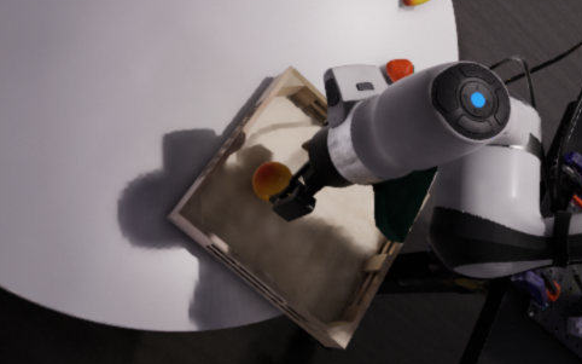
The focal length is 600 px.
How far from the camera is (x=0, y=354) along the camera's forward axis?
1.339m

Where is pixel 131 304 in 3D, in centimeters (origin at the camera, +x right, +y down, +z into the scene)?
(-20.5, 15.6, 76.9)

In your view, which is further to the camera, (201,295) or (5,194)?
(201,295)

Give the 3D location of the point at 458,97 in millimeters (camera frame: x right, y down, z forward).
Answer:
(138, -70, 499)

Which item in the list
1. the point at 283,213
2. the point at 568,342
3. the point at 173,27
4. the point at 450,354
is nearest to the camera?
the point at 283,213

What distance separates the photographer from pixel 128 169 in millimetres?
798

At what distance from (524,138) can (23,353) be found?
4.030 feet

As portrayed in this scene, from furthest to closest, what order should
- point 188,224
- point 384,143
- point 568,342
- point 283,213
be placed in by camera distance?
1. point 568,342
2. point 188,224
3. point 283,213
4. point 384,143

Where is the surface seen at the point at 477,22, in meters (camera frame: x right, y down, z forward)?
(0.692, -0.592, 2.238)

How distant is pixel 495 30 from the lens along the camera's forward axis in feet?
7.461

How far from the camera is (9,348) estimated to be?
134.9 cm

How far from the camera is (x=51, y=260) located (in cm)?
73.5

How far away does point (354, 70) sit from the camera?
64.2 centimetres

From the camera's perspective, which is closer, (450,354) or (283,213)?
(283,213)

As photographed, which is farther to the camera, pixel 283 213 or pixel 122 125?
pixel 122 125

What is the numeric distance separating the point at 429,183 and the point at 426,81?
21.2cm

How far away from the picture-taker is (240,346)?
1.596m

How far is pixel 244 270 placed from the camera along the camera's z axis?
2.659 feet

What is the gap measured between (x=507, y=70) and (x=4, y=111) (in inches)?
76.66

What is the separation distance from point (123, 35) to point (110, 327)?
0.864m

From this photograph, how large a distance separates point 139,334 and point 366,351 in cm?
66.9

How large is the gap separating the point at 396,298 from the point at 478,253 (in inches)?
53.05

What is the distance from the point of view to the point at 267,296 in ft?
2.764
